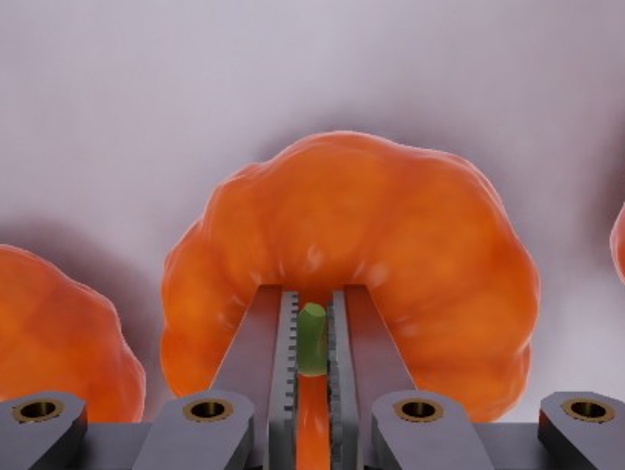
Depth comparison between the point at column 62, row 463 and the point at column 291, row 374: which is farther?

Of the two, the point at column 62, row 463 and the point at column 291, row 374, the farther is the point at column 291, row 374.

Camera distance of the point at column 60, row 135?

The range from the camera to the point at column 60, row 135 is 0.213 metres.

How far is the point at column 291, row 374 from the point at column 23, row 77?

distance from the point at column 291, row 374 to the point at column 23, row 77 is roughly 0.132 metres

